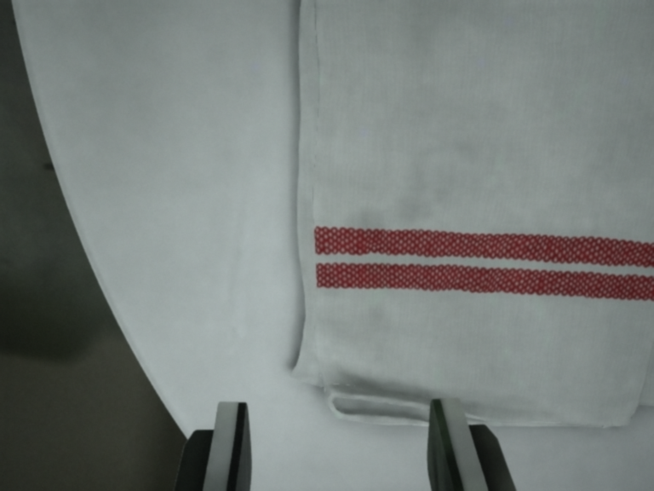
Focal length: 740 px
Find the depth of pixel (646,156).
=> 270 millimeters
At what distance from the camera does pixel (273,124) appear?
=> 271 millimeters
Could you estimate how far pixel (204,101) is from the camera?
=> 268 millimeters
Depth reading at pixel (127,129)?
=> 272 millimeters
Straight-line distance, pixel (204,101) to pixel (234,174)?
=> 29 millimeters
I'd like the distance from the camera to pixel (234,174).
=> 279 millimeters
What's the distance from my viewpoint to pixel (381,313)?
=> 295 millimeters
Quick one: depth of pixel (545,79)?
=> 258 millimeters
